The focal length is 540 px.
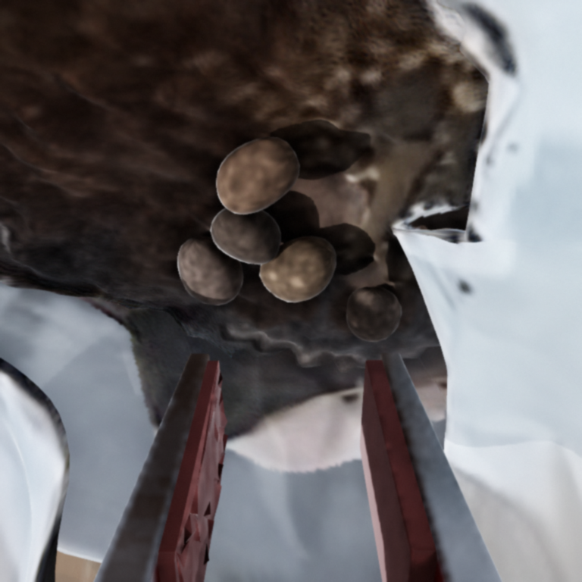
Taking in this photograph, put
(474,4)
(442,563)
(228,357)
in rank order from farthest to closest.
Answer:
(228,357) → (474,4) → (442,563)

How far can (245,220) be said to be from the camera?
4.39 inches

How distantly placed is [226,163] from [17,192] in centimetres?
4.0

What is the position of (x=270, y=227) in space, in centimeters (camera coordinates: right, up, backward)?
(-0.4, 1.4, -11.6)

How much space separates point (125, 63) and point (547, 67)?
0.06m

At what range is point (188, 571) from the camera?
0.07 m

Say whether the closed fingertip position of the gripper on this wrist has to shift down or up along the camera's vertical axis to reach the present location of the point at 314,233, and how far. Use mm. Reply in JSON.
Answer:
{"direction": "up", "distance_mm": 36}

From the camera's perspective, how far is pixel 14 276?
0.12 meters

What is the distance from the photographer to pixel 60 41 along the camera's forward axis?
72 millimetres

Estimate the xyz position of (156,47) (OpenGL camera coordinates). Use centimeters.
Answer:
(-1.9, 3.5, -7.6)

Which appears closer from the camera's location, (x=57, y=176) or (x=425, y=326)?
(x=57, y=176)

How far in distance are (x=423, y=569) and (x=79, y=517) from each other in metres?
0.10

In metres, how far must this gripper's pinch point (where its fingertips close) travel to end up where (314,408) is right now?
0.06

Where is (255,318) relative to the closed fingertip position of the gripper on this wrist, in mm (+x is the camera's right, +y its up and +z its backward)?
(-11, 14, -45)

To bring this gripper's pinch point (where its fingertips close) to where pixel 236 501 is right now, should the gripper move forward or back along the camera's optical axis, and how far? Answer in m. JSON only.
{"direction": "forward", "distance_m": 0.045}

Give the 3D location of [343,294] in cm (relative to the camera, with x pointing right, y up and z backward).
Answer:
(1.4, -0.1, -13.9)

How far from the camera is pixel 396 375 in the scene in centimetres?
9.4

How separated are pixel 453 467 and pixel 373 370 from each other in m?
0.03

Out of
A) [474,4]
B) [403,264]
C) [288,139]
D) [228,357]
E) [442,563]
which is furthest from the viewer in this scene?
[228,357]

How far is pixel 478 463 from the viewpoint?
0.349 ft

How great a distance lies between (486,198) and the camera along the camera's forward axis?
10.0 centimetres

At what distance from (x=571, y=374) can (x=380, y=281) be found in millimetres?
56

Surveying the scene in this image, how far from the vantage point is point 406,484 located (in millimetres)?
72

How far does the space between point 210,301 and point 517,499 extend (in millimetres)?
77

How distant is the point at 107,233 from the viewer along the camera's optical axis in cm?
11.8

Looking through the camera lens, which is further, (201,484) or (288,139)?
(288,139)

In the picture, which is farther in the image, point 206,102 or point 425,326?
point 425,326
